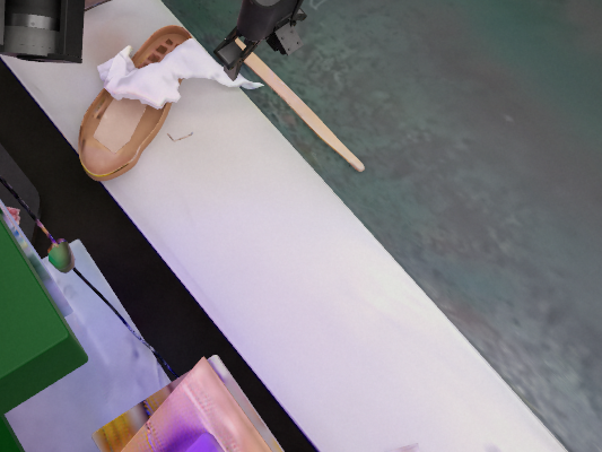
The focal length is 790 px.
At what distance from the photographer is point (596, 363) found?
1.08 meters

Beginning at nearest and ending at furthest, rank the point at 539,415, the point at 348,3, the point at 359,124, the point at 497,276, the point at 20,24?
the point at 20,24, the point at 539,415, the point at 497,276, the point at 359,124, the point at 348,3

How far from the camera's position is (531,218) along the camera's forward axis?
116.0 cm

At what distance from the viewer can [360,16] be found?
1289 millimetres

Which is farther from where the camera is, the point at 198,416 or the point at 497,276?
the point at 497,276

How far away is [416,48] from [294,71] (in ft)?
0.67

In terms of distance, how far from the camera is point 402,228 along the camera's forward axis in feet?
3.75

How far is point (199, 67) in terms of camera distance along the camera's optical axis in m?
1.14

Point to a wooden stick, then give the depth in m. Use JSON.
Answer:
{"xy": [270, 78], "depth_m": 1.224}

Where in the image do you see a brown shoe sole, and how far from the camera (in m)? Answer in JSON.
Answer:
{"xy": [115, 128], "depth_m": 1.114}

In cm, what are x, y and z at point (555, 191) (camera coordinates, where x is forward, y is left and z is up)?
(118.0, -38.5, 5.2)

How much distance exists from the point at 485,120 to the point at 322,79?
26.3 cm

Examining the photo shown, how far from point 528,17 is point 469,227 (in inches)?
16.09

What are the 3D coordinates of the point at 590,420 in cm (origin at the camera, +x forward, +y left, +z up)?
(104.5, -38.8, -26.1)

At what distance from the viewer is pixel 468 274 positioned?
111.9 cm

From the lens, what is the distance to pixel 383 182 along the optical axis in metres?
1.17

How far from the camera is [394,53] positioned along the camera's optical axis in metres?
1.26

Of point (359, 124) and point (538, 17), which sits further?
point (538, 17)

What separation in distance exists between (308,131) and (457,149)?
9.06 inches

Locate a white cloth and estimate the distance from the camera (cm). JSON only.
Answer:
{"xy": [193, 59], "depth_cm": 113.5}
